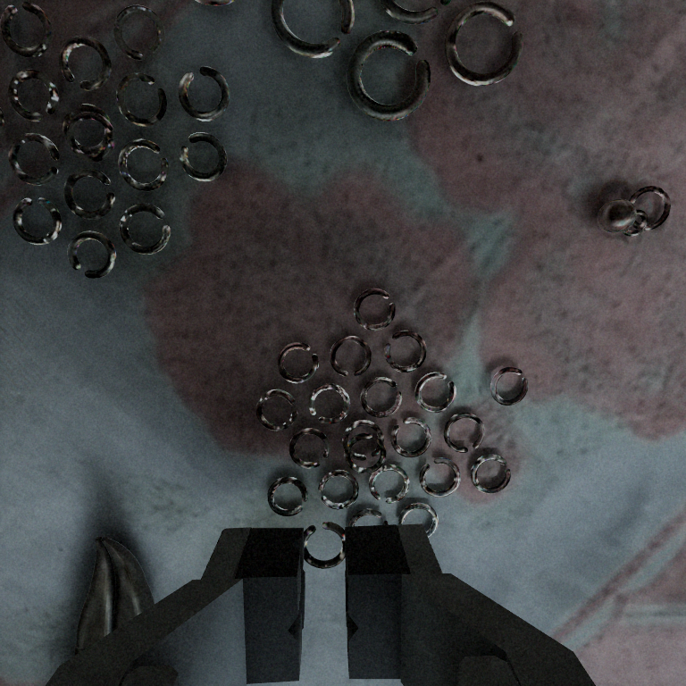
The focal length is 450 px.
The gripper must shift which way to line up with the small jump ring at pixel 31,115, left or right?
left
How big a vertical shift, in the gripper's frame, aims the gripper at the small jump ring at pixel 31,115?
up: 85 millimetres
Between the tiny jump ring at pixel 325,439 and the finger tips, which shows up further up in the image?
the tiny jump ring at pixel 325,439
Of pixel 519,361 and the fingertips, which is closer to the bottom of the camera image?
the fingertips
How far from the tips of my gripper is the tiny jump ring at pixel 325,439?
23 millimetres
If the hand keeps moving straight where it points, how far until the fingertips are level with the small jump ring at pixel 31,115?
11 millimetres
